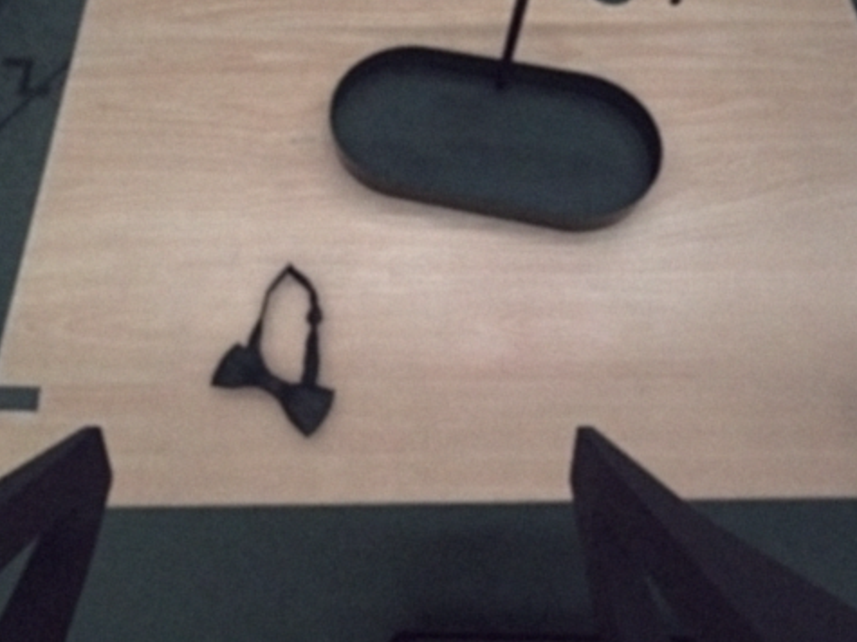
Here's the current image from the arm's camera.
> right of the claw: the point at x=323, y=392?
No
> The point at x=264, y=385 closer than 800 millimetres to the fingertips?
Yes
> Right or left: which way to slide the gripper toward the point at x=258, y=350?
Left
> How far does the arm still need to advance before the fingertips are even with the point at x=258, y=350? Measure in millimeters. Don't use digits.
Three hundred forty-one millimetres
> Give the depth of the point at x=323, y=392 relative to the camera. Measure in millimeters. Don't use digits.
Five hundred twenty-four millimetres
